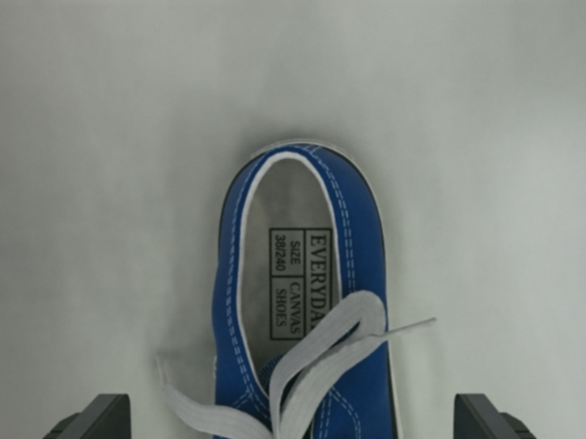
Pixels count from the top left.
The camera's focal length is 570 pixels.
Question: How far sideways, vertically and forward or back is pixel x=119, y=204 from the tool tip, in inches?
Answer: left 3.0 in; up 2.1 in; forward 3.7 in

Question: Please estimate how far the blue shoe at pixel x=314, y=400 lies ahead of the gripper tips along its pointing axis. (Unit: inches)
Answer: 0.8 in

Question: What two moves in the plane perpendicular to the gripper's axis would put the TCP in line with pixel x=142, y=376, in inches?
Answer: left 2.7 in; down 0.9 in

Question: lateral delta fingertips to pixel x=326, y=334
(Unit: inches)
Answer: right 0.4 in

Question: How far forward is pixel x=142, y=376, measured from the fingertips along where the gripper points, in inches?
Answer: 3.7 in

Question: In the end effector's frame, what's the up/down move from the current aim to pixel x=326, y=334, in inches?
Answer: up 0.7 in

